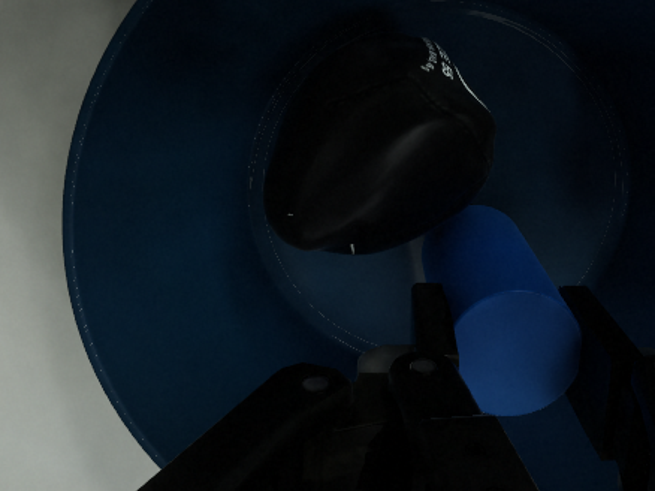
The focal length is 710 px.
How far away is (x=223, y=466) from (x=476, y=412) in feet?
0.125

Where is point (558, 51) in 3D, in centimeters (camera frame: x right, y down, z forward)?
(6.6, -5.6, 19.8)

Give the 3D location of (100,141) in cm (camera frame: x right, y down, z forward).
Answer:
(-4.9, -2.3, 15.8)

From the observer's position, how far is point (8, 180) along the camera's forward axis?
8.97 inches

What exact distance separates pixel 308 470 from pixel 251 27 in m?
0.106

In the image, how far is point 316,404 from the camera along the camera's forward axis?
112mm

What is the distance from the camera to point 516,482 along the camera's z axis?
87mm

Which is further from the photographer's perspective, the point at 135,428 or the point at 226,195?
the point at 226,195

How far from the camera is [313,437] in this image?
116 millimetres

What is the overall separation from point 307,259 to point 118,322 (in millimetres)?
67

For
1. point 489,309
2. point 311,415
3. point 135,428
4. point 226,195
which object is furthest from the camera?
point 226,195

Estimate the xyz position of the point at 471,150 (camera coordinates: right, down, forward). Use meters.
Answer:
(0.034, -0.023, 0.167)

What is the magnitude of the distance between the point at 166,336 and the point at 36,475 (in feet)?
0.364

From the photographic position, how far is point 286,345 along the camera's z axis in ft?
0.723

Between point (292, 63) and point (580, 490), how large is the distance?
0.142 meters

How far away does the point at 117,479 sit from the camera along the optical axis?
0.261m

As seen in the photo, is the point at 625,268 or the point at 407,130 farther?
the point at 625,268

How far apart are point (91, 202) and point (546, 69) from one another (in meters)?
0.128

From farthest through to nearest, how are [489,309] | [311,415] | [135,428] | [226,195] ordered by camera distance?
[226,195], [135,428], [489,309], [311,415]

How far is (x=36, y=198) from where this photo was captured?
0.752 feet

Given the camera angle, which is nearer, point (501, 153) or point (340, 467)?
point (340, 467)

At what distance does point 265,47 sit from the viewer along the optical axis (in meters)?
0.186

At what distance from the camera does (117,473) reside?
0.854 feet
